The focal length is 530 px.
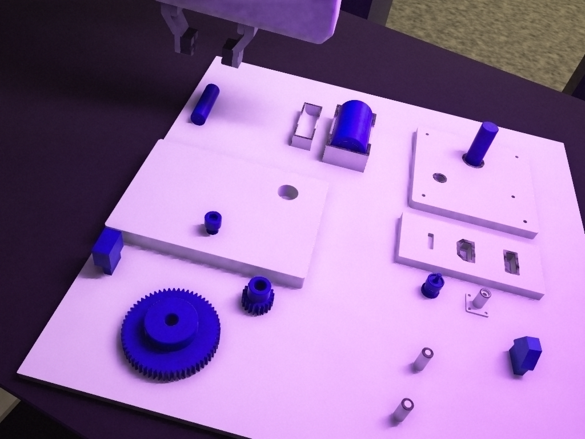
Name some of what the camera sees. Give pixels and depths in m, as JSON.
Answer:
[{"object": "small blue gear", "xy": [261, 287], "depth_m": 0.363}, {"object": "blue rod", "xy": [473, 155], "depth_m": 0.489}, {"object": "large blue gear", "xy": [180, 335], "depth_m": 0.321}, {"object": "flat blue plug", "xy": [522, 350], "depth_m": 0.352}, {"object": "round blue connector", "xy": [428, 291], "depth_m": 0.391}, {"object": "thin blue battery", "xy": [202, 111], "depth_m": 0.483}]

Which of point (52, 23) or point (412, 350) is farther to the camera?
point (52, 23)

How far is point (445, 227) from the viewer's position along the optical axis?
435mm

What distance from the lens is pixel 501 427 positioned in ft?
1.094

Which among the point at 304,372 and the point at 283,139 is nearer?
the point at 304,372

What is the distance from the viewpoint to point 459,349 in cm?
36.8

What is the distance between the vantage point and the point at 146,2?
25.31 inches

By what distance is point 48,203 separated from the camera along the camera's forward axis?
41.0 cm

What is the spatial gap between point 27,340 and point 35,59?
0.325 meters

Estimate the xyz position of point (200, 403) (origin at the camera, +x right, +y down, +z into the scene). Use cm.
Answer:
(-5.5, 11.1, 31.6)

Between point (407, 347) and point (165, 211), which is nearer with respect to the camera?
point (407, 347)

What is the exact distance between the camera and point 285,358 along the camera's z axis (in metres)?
0.344

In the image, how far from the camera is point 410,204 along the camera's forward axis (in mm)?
456

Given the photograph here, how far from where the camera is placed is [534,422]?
0.339 m

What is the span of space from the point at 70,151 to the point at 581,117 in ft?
1.820

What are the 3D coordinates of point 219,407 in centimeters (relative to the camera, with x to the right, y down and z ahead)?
(-4.4, 11.3, 31.6)

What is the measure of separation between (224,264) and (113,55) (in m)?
0.306

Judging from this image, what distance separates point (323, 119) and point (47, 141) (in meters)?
0.255
